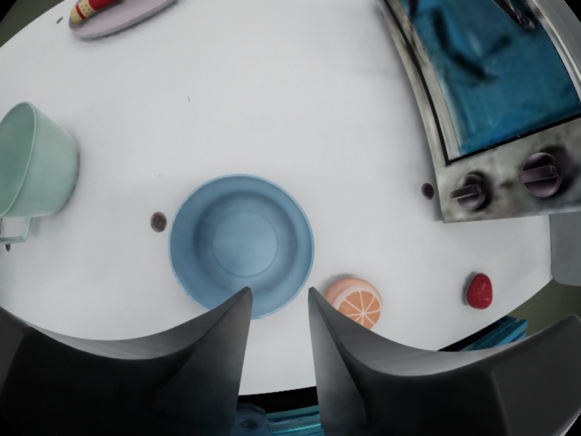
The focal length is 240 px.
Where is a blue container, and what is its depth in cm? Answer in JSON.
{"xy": [246, 247], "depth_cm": 22.0}
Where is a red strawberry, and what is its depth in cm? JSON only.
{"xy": [483, 295], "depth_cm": 22.4}
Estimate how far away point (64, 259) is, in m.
0.196
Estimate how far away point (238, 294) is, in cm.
10.2
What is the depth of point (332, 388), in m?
0.057
